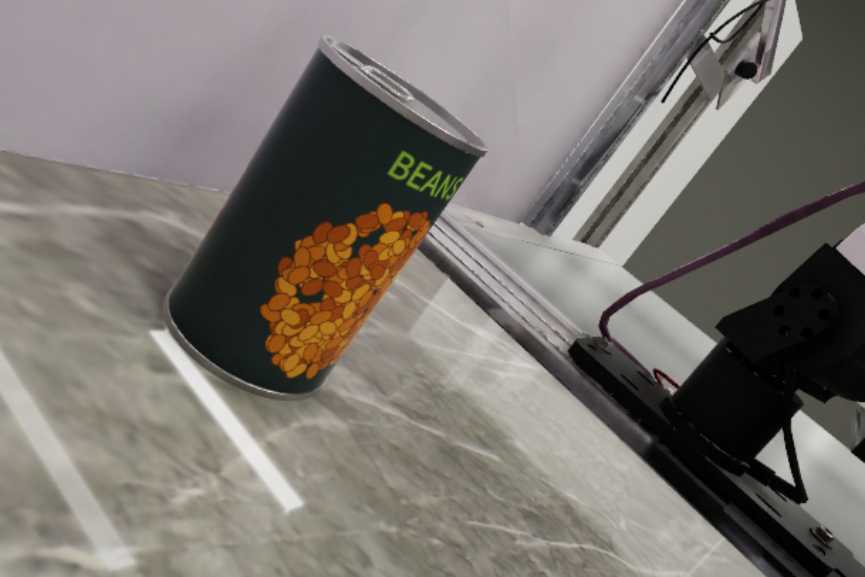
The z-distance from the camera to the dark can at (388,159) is 22.3 cm.
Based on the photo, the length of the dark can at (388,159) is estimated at 11.9 cm.
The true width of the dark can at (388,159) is 6.1 cm.
